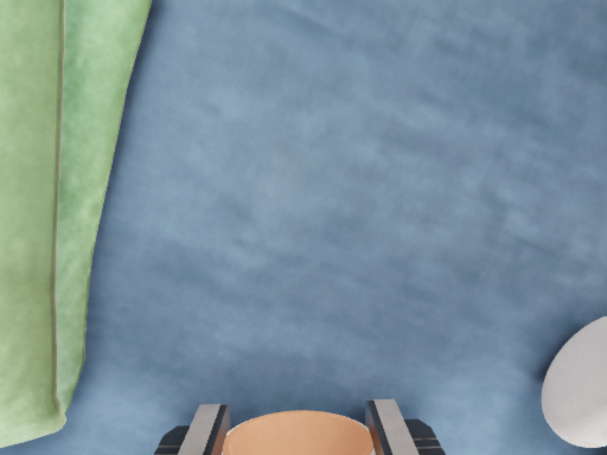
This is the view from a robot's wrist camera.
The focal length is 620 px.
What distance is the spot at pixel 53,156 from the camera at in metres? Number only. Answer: 0.126
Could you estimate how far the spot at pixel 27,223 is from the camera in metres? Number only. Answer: 0.126
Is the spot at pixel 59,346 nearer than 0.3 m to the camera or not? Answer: Yes.
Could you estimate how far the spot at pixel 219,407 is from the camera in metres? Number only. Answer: 0.145
